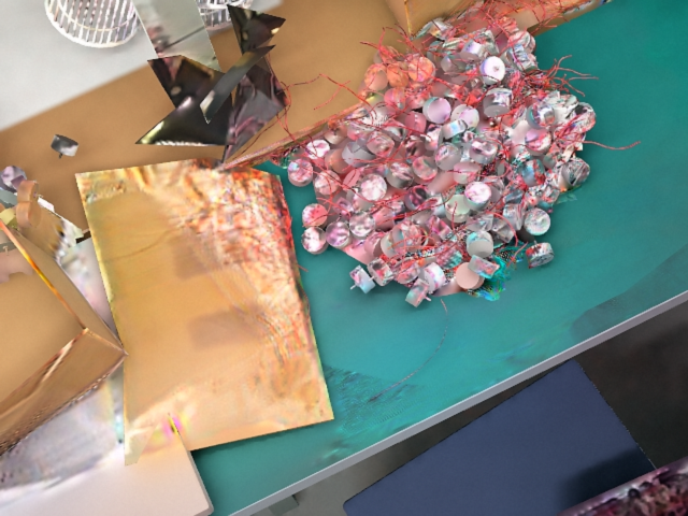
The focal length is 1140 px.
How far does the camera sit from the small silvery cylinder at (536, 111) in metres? 1.040 m
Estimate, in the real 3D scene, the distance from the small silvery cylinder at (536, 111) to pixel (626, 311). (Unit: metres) 0.199 m
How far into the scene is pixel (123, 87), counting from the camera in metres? 1.146 m
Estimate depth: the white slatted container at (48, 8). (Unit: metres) 1.127 m
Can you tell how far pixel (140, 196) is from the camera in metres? 1.091 m
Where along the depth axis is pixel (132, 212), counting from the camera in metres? 1.085 m
